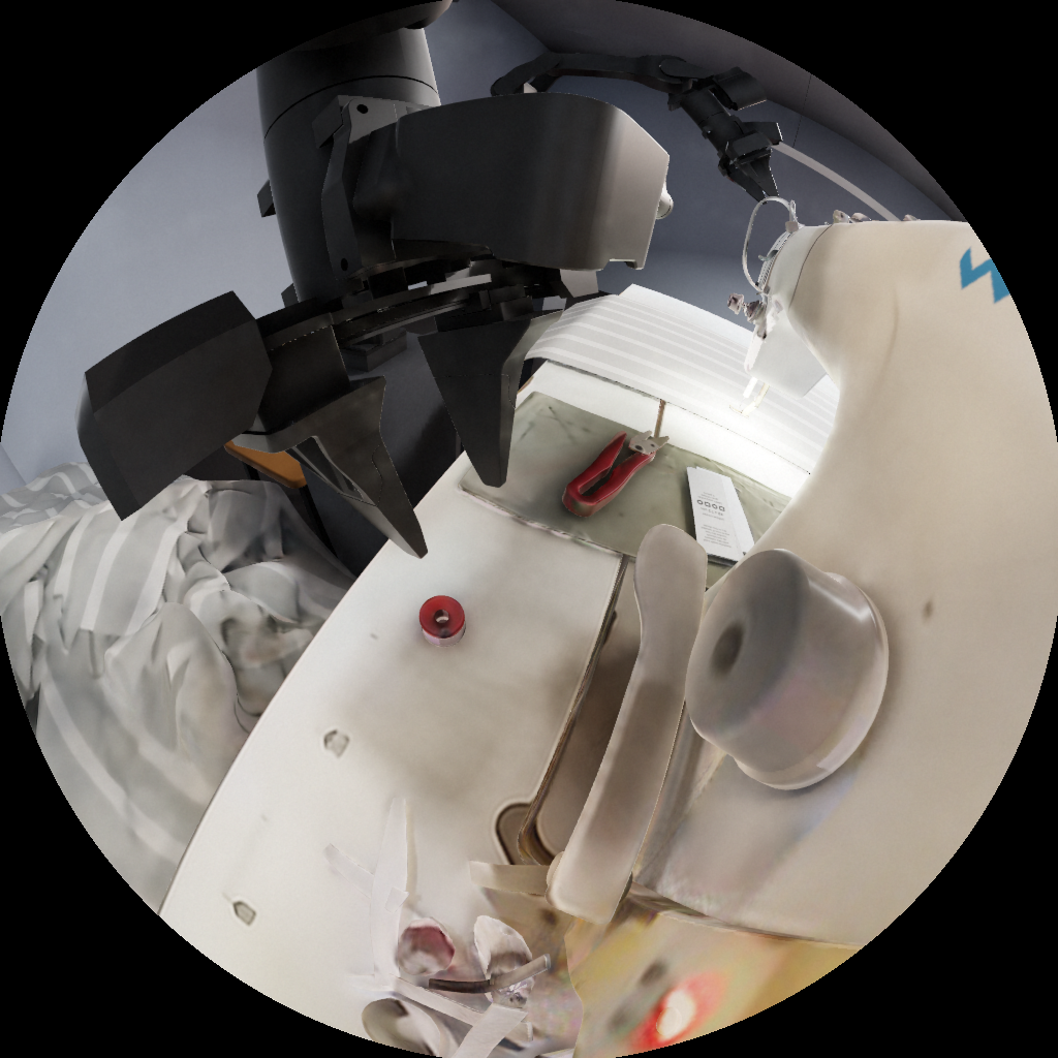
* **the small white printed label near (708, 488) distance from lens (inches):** 9
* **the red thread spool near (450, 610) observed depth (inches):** 6
